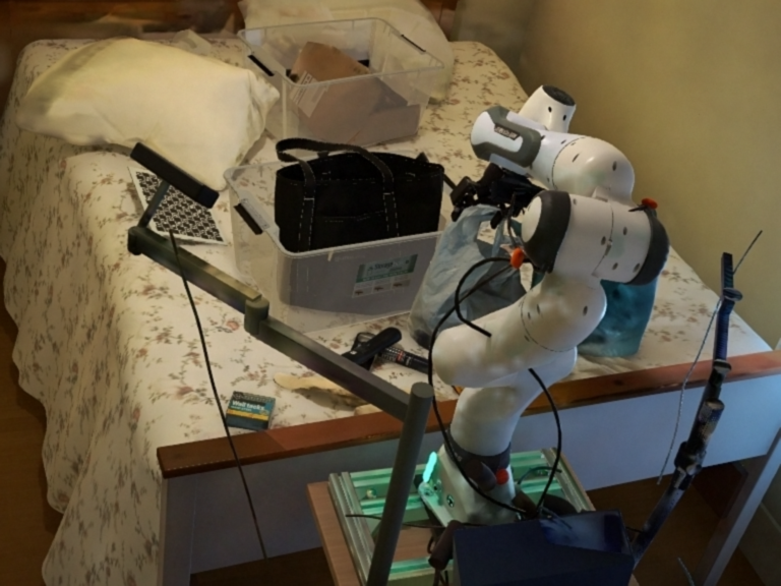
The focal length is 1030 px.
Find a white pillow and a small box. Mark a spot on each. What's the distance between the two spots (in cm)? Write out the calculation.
White pillow: pixel (207, 118), depth: about 284.1 cm
Small box: pixel (243, 407), depth: about 210.6 cm
Offset in the image plane: about 74.4 cm
Depth offset = 284.1 - 210.6 = 73.5 cm
Distance = sqrt(offset in the image plane^2 + depth offset^2) = sqrt(74.4^2 + 73.5^2) = 104.6 cm
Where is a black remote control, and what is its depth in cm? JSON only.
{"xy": [367, 349], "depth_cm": 231.1}
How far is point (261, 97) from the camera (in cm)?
297.3
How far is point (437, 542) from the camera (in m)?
1.77
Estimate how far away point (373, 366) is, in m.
2.34
